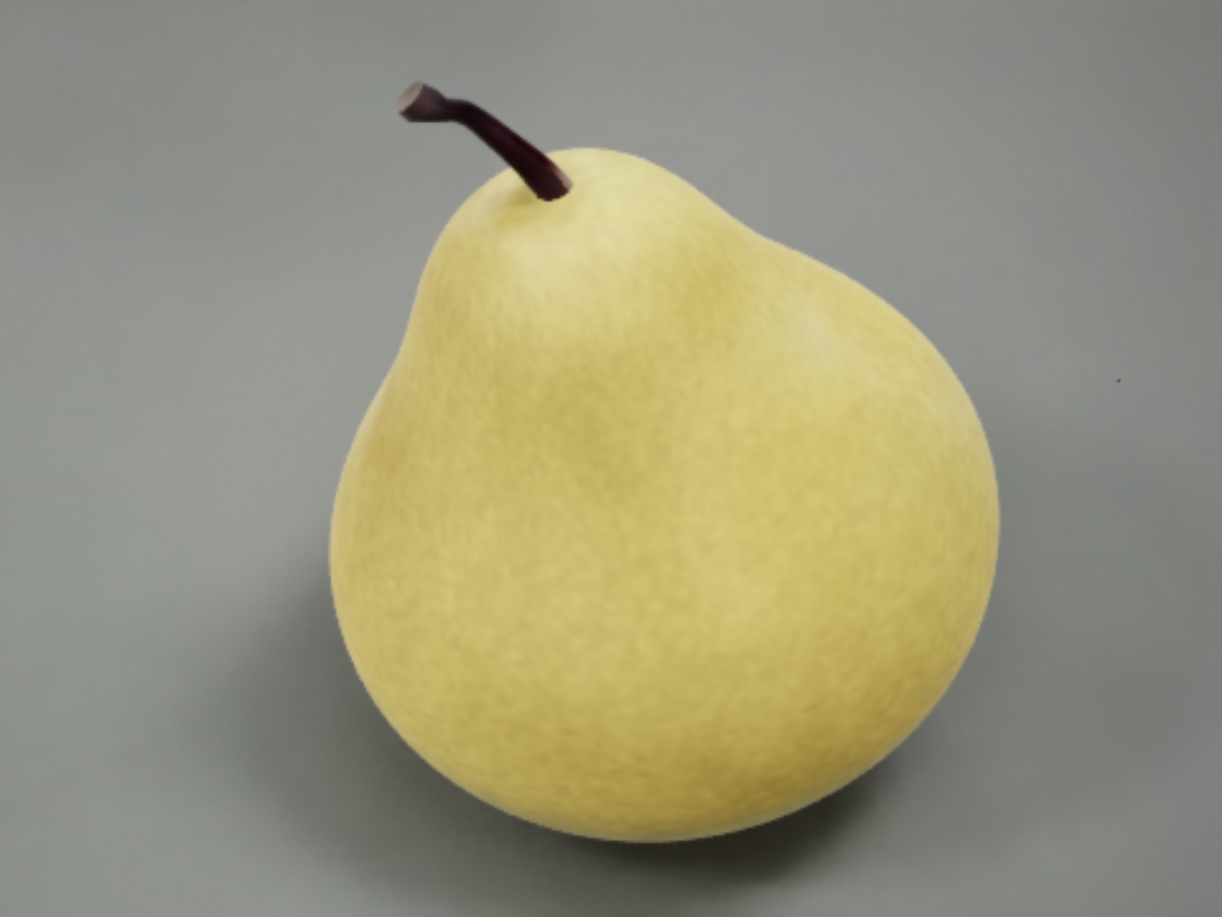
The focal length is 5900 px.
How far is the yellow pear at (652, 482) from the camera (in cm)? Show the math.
Actual span ≈ 7.2 cm
Endpoints: (357, 437), (997, 535)
Span in pixels = sqrt((997 - 357)^2 + (535 - 437)^2) = 647 px
Depth = focal length * actual span / span in pixels = 5900 * 7.2 / 647 = 65.7 cm
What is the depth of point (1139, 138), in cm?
76.1
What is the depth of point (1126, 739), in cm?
68.4
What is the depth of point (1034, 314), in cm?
73.8
